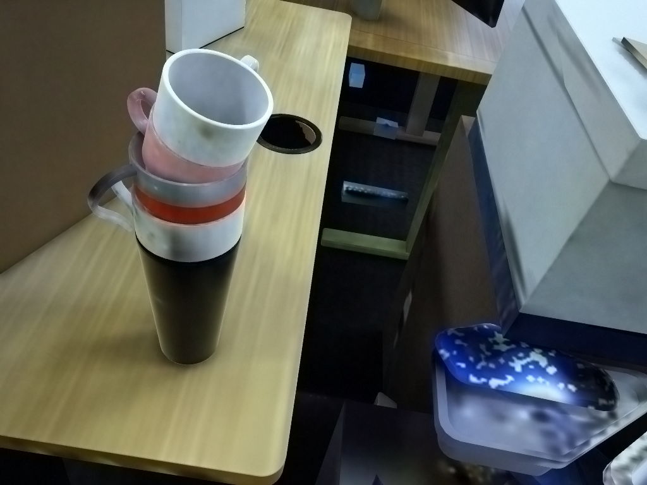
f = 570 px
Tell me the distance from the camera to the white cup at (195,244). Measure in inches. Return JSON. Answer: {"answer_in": 14.4}
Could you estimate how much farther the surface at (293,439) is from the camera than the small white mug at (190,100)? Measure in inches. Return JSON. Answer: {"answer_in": 38.0}
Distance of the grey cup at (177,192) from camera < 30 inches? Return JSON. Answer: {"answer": true}
